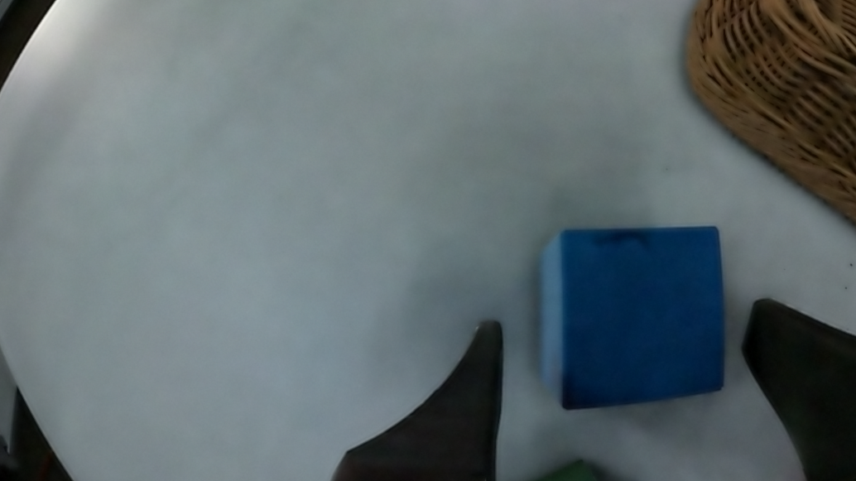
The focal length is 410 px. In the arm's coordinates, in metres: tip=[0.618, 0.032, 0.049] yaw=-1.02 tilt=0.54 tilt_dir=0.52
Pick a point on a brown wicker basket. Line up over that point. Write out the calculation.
Brown wicker basket: pixel (843, 27)
Spot straight below the gripper: (606, 330)
Gap right in the picture ≈ 0.108 m
Gap up in the picture ≈ 0.113 m
Picture right, in the arm's axes = (cos(yaw), sin(yaw)) = (cos(-1.02), sin(-1.02)) = (0.523, -0.852)
Picture up, in the arm's axes = (-sin(yaw), cos(yaw)) = (0.852, 0.523)
Move = gap right × picture right + gap up × picture up = 0.108 × (0.523, -0.852) + 0.113 × (0.852, 0.523) = (0.153, -0.033) m
Goal = tip + move = (0.618, 0.032) + (0.153, -0.033) = (0.771, -0.001) m
Distance to move = √(0.153² + (-0.033)²) = 0.157 m
Lined up already (within 0.02 m)? 0.157 ≥ 0.02, so no
